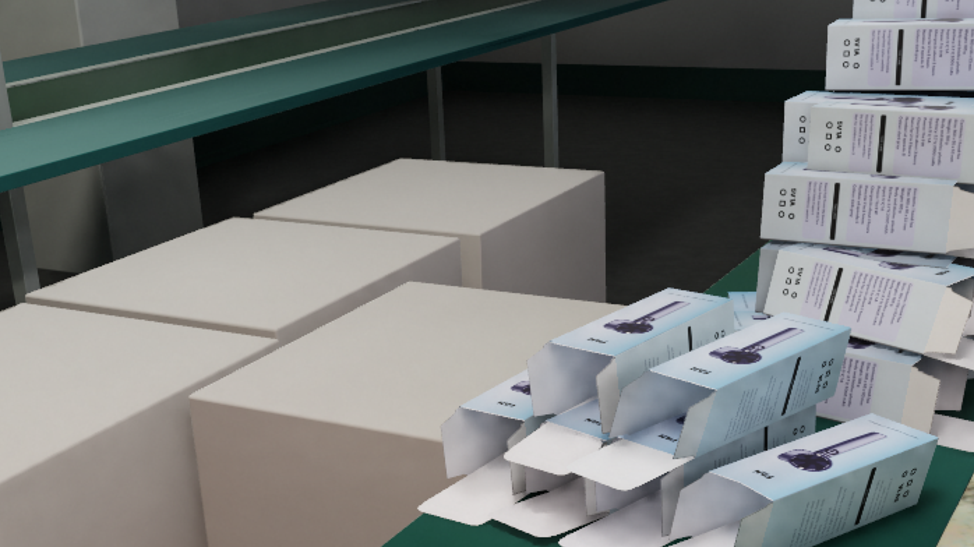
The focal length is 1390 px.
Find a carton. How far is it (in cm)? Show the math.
Pixel: (716, 383)
Endpoints: (687, 353), (728, 442)
Apparent size = √((728 - 687)² + (442 - 353)²) = 98 px
True size ≈ 6.9 cm
Depth = focal length × true size / apparent size = 1390 × 6.9 / 98 = 97.9 cm
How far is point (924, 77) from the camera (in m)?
1.227
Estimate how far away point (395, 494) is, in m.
1.571
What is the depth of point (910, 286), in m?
1.112
